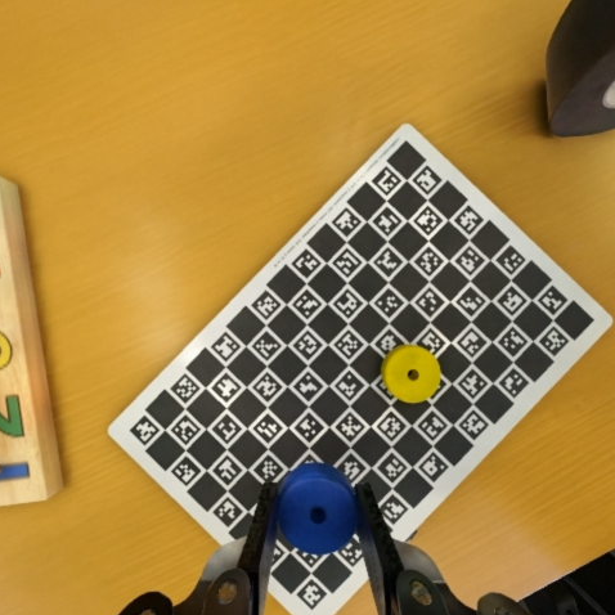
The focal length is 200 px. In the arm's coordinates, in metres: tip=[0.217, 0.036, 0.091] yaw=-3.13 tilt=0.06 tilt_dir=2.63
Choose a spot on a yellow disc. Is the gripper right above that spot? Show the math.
Yellow disc: at (403, 390)
Spot straight below the gripper: (310, 450)
Offset right in the picture ≈ 0.060 m
Offset up in the picture ≈ 0.044 m
Picture right, in the arm's axes = (cos(yaw), sin(yaw)) = (cos(-3.13), sin(-3.13)) = (-1.000, -0.012)
Picture up, in the arm's axes = (-sin(yaw), cos(yaw)) = (0.012, -1.000)
Move = offset right · picture right + offset up · picture up = 0.060 · (-1.000, -0.012) + 0.044 · (0.012, -1.000) = (-0.059, -0.045) m
Goal = tip + move = (0.217, 0.036) + (-0.059, -0.045) = (0.158, -0.009) m
Distance to move = √((-0.059)² + (-0.045)²) = 0.074 m
Lined up (within 0.02 m)? 0.074 ≥ 0.02, so no
